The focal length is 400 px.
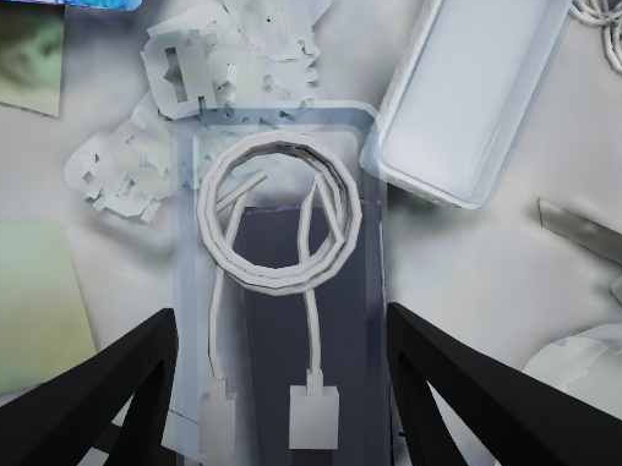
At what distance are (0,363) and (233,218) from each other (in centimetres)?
16.9

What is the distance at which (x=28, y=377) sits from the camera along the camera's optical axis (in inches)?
7.76

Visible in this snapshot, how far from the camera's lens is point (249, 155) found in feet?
0.399

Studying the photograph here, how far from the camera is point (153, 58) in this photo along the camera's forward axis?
186 mm

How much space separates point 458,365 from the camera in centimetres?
7.6

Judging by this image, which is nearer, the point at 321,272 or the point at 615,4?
the point at 321,272

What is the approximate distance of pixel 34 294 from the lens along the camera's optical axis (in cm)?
19.5

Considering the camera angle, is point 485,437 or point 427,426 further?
point 427,426

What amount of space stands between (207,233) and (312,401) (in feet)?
0.201

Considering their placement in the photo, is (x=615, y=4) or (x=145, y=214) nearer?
(x=145, y=214)

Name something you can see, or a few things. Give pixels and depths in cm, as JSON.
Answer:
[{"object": "white plastic tray", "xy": [470, 125], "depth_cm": 20.4}, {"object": "white coiled charging cable", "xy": [320, 416], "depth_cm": 12.3}]

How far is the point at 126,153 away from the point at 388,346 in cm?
15.1

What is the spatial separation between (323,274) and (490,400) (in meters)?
0.063

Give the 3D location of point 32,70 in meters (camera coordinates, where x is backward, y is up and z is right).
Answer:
(-0.185, 0.079, -0.134)

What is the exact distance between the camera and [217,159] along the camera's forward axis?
116mm

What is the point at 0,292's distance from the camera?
0.192m

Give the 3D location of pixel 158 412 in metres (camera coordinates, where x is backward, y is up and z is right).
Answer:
(-0.098, -0.045, -0.038)

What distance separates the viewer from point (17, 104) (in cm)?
18.5
